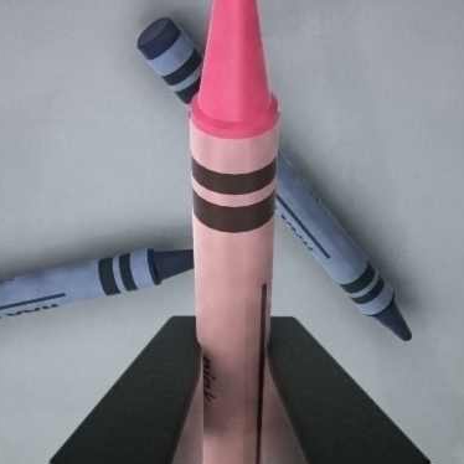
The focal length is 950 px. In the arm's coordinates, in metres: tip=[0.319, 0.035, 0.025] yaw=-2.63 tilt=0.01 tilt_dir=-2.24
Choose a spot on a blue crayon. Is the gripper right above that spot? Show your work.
Blue crayon: pixel (133, 263)
Where the gripper would land: (223, 49)
Error right in the image ≈ -0.018 m
Error up in the image ≈ -0.045 m
Image right, in the arm's axes = (cos(yaw), sin(yaw)) = (cos(-2.63), sin(-2.63)) = (-0.872, -0.490)
Image up, in the arm's axes = (-sin(yaw), cos(yaw)) = (0.490, -0.872)
Move = error right × image right + error up × image up = -0.018 × (-0.872, -0.490) + (-0.045) × (0.490, -0.872) = (-0.006, 0.048) m
New position = tip + move = (0.319, 0.035) + (-0.006, 0.048) = (0.313, 0.083) m
Length of the move = √((-0.006)² + 0.048²) = 0.048 m
Lined up (within 0.02 m)? 0.048 ≥ 0.02, so no
